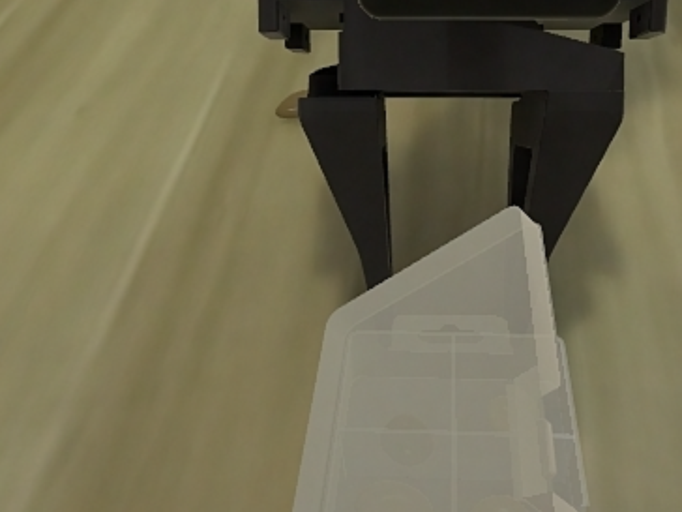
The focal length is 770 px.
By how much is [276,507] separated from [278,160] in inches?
5.96

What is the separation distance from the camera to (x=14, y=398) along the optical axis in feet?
0.793

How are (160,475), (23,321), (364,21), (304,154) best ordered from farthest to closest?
(304,154), (23,321), (160,475), (364,21)

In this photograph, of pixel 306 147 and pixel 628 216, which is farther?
pixel 306 147

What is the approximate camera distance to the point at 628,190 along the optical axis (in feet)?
0.953

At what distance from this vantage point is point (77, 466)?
0.733ft

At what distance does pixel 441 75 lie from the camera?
188 mm

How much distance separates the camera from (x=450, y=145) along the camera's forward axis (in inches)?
12.47

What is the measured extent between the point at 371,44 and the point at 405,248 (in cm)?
10.2

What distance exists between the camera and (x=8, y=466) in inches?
8.86

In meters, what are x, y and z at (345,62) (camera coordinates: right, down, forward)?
(0.001, -0.048, 0.190)

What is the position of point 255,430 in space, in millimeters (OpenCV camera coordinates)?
(-25, 51, 227)

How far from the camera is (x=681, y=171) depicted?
0.972ft

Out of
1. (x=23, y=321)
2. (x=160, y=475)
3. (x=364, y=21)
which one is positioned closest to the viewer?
(x=364, y=21)

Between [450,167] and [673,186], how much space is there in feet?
0.284

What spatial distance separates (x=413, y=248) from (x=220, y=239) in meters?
0.071

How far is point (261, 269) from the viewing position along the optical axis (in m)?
0.274

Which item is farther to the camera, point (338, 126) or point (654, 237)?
point (654, 237)

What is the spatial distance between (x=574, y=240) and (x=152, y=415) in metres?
0.155

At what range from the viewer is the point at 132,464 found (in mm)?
223

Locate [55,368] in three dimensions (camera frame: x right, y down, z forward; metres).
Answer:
(-0.090, 0.035, 0.249)

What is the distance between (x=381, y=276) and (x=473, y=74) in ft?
0.201
